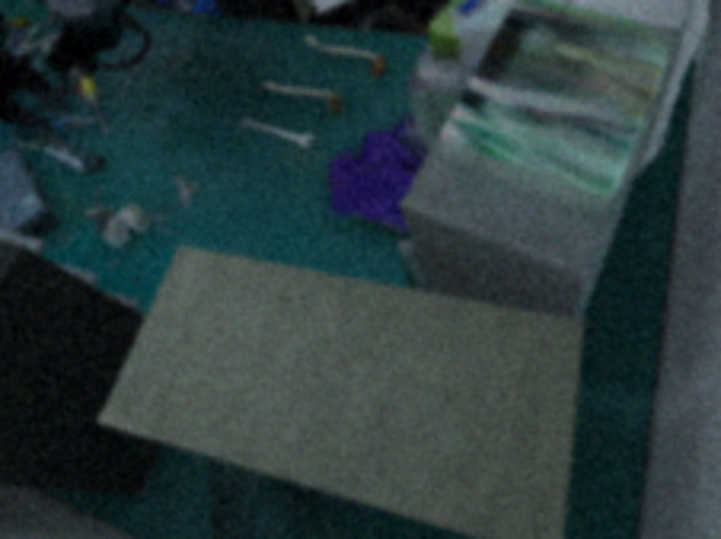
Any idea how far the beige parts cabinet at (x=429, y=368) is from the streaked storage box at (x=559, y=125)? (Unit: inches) Roughly 8.1 inches.
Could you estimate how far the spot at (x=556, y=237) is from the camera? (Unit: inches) Roughly 15.8 inches.
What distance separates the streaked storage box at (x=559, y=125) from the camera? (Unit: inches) Roughly 17.0 inches.
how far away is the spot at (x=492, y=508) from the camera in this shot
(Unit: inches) Roughly 14.8 inches.
